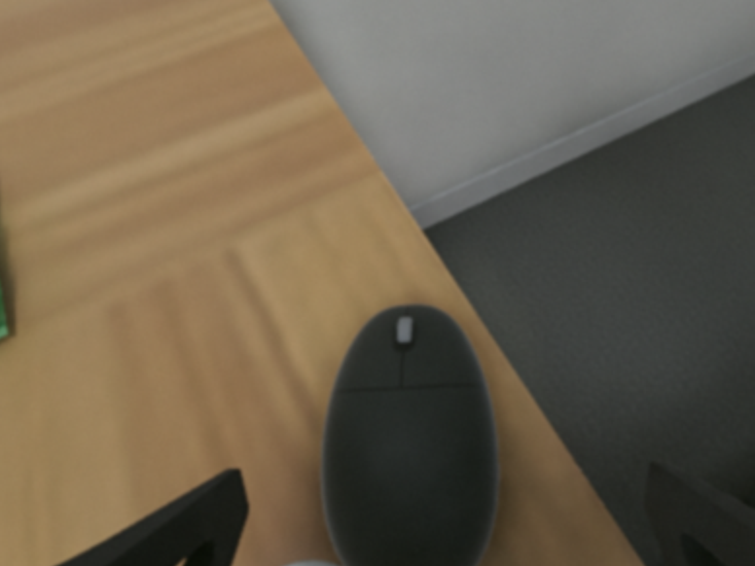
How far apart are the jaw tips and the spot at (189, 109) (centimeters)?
33.3 cm
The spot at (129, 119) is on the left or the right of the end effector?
left
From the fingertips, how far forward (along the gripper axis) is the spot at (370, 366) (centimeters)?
6.3 cm
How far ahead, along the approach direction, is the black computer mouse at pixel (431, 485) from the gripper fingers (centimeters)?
2.8 cm
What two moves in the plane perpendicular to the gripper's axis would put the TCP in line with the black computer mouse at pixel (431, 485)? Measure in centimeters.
left: 0.4 cm; down: 2.8 cm
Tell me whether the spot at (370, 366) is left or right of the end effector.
left
